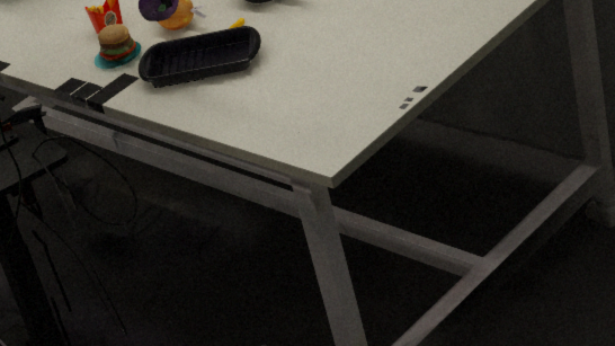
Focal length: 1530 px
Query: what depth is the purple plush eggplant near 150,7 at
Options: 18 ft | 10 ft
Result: 10 ft
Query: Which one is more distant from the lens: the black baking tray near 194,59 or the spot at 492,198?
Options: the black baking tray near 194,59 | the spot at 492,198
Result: the spot at 492,198
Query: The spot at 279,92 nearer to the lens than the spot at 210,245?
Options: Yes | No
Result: Yes
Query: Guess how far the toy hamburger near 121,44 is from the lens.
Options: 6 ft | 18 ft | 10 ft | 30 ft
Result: 10 ft
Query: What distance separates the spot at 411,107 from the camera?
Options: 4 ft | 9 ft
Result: 9 ft
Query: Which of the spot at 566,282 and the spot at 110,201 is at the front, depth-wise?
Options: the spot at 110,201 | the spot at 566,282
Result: the spot at 566,282
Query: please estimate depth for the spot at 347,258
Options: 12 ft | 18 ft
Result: 12 ft
